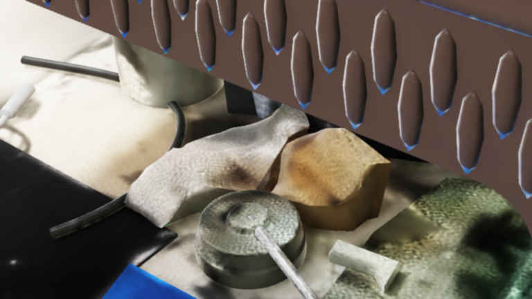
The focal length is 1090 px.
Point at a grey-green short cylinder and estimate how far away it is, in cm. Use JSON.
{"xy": [244, 255], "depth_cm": 73.7}
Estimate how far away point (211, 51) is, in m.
0.404
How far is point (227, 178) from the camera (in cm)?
81.1
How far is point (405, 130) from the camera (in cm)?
36.2
